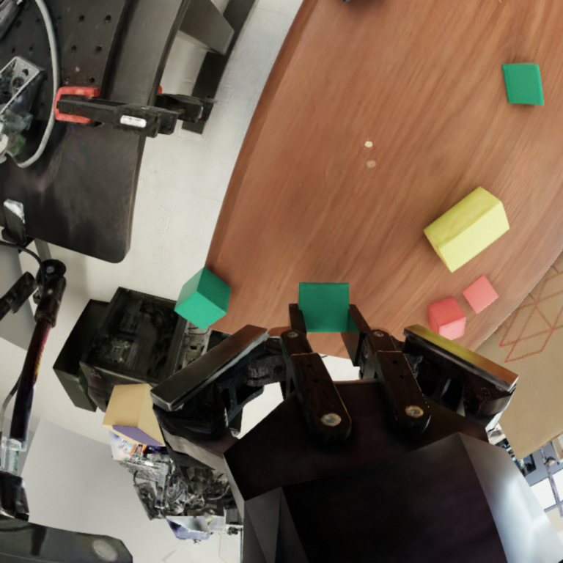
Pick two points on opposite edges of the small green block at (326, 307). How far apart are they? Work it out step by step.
Real size ≈ 3.0 cm
Endpoints: (298, 307), (349, 307)
Size in the image = 349 - 298 = 51 px
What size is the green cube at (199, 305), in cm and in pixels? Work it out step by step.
Real size ≈ 4.1 cm
Endpoints: (187, 320), (220, 279)
Size in the image = sqrt((220 - 187)^2 + (320 - 279)^2) = 53 px
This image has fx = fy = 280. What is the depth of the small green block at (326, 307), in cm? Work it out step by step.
Depth = focal length * real size / size in the image = 280 * 3.0 / 51 = 16.5 cm
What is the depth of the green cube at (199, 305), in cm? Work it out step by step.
Depth = focal length * real size / size in the image = 280 * 4.1 / 53 = 21.7 cm
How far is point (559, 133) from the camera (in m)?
0.130
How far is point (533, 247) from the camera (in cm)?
20.4
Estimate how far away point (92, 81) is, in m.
0.142
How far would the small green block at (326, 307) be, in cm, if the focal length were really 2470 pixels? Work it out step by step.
Depth = focal length * real size / size in the image = 2470 * 3.0 / 51 = 145.3 cm
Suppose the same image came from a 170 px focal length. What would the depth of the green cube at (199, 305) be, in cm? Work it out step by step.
Depth = focal length * real size / size in the image = 170 * 4.1 / 53 = 13.2 cm
